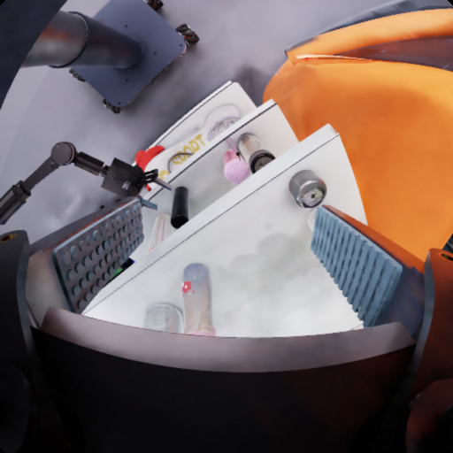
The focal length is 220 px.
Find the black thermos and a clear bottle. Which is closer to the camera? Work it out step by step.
Black thermos: at (183, 194), depth ≈ 73.2 cm
Clear bottle: at (249, 142), depth ≈ 60.1 cm
Comparison: 60.1 < 73.2
Answer: clear bottle
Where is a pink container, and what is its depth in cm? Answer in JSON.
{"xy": [234, 169], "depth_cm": 61.5}
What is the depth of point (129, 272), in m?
0.503
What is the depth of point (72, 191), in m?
1.387
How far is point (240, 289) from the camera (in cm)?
57.8
